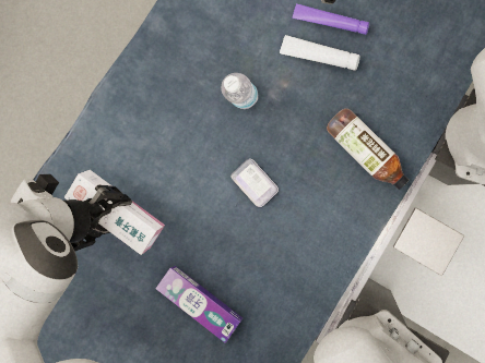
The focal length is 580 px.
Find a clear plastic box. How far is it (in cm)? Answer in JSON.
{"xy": [263, 190], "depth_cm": 122.9}
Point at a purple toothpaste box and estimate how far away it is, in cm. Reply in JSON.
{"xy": [192, 293], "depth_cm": 120.6}
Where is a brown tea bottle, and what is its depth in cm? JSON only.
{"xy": [351, 129], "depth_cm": 118.6}
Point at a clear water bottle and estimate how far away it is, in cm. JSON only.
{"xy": [244, 99], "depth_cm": 116.8}
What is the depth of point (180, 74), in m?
1.309
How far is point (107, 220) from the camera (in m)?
1.105
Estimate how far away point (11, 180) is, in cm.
209.8
